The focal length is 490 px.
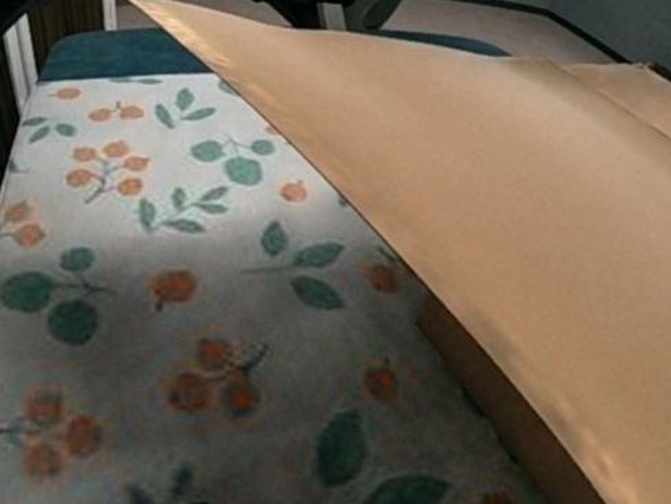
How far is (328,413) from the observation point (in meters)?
0.24

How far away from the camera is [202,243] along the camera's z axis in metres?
0.31

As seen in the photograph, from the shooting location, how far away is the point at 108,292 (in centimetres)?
26.1

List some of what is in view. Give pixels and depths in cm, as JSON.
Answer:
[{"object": "cardboard box", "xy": [634, 283], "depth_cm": 5.9}]

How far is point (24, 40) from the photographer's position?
59.0 centimetres

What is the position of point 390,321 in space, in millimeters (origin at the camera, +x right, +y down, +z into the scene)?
(34, 41, 294)

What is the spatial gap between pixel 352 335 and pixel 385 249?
7.8cm

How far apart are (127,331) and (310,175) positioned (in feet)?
0.64

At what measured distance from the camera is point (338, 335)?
0.915 ft

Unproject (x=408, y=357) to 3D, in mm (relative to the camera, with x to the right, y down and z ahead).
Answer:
(44, 60, 278)

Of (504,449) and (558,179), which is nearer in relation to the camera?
(558,179)

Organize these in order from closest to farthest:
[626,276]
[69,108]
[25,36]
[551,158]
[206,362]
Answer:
[626,276] < [551,158] < [206,362] < [69,108] < [25,36]

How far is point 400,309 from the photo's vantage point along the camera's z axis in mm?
303

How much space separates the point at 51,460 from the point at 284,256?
0.18 meters

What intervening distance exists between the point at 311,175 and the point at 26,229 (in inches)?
8.55

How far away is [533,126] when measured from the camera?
0.331ft

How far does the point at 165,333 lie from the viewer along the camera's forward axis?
25.2 cm

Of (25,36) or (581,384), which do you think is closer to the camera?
(581,384)
